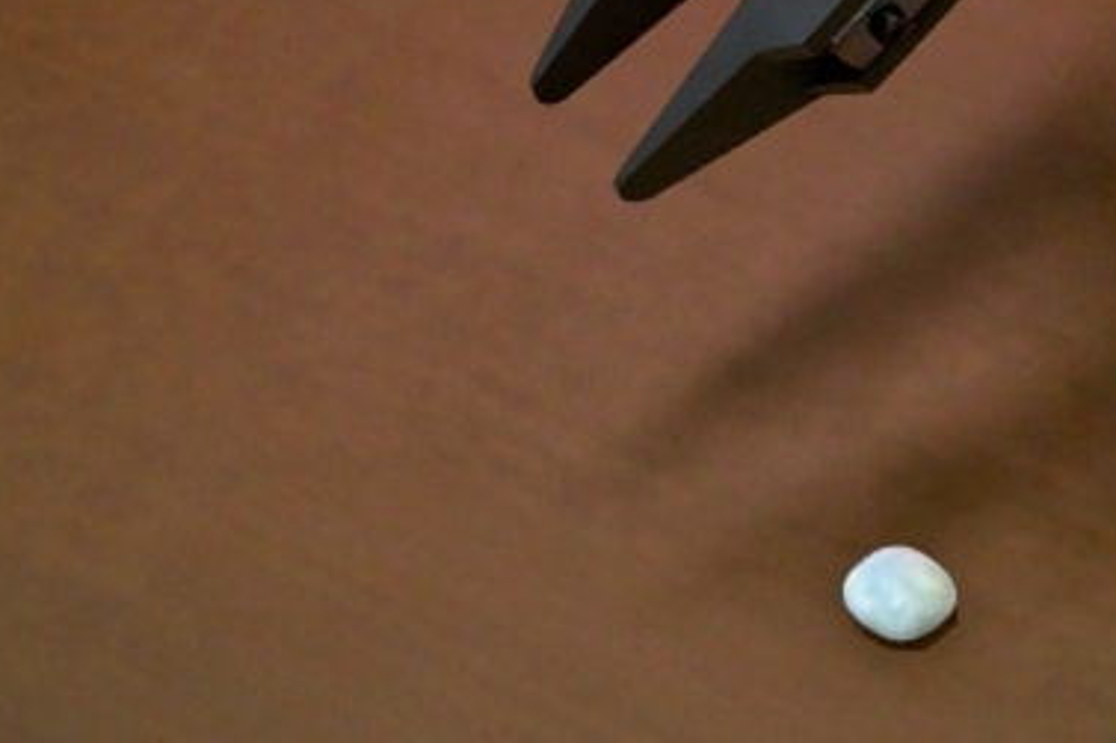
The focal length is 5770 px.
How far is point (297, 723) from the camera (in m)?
0.819
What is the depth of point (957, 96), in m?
0.914
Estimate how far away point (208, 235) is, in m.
0.890
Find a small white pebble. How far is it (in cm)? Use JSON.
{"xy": [919, 587], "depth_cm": 83.0}
